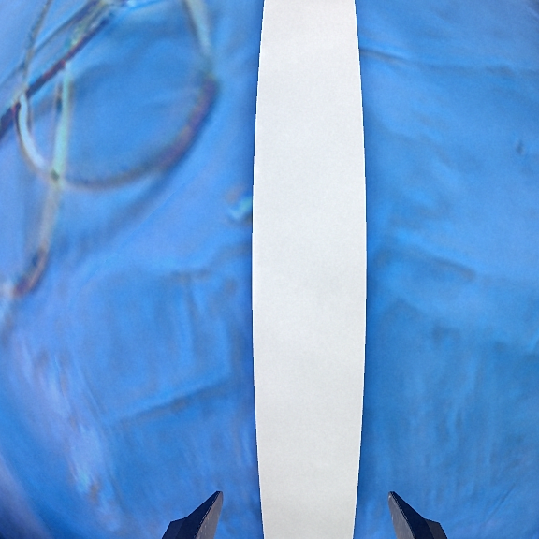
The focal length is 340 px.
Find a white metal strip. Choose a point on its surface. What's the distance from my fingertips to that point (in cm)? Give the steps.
Where the fingertips would meet: at (305, 494), depth ~ 13.3 cm
White metal strip: at (298, 249), depth ~ 13.5 cm
Forward = object depth - fingertip depth = 13.5 - 13.3 = 0.2 cm
Right of the fingertips ~ -0.2 cm
Down from the fingertips ~ -11.1 cm
Straight-line distance = sqrt(forward**2 + right**2 + down**2) = sqrt(0.2**2 + (-0.2)**2 + (-11.1)**2) = 11.1 cm
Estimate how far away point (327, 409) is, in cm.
13.6
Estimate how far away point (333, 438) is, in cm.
13.6
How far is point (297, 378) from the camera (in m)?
0.136
